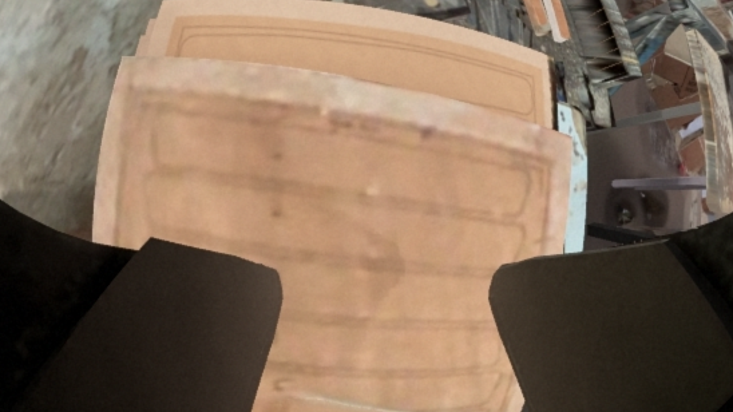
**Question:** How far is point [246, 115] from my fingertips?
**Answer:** 7.7 centimetres

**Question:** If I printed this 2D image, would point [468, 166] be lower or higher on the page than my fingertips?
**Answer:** higher

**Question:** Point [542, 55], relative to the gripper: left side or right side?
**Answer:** right

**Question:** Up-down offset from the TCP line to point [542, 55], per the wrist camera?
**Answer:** 5.5 centimetres up

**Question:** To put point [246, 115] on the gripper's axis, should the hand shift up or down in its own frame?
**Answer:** up

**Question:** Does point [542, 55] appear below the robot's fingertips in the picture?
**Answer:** no

